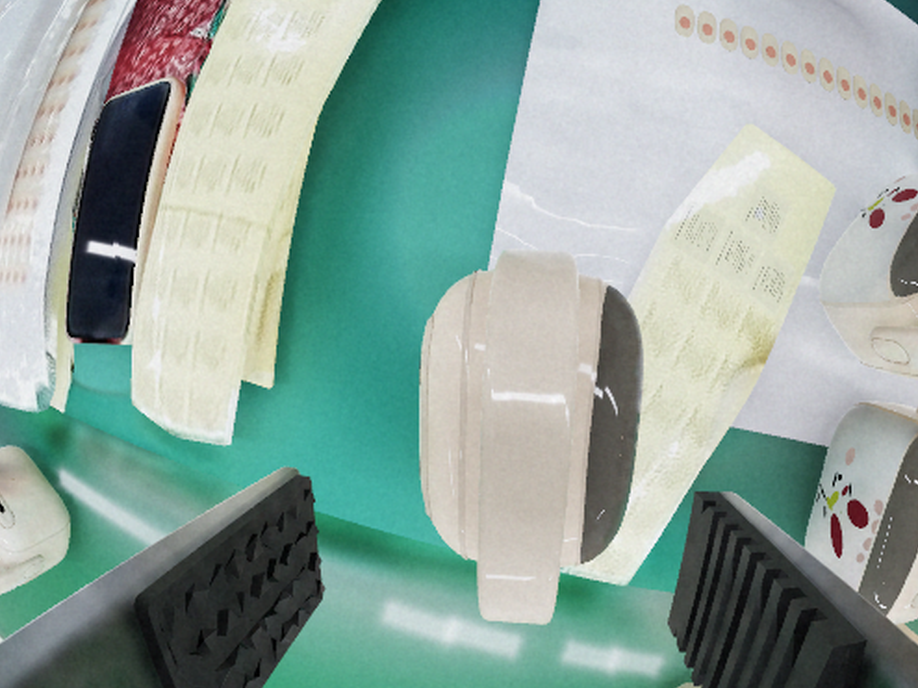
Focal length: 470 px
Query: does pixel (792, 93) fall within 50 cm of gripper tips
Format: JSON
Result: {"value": true}
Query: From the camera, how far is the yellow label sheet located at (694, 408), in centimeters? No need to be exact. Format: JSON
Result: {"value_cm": 21}
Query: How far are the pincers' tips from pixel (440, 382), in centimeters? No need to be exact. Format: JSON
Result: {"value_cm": 8}
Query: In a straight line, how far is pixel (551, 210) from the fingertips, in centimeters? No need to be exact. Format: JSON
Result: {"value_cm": 18}
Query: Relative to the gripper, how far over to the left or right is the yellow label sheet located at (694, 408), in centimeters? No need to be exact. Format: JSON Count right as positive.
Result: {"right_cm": 8}
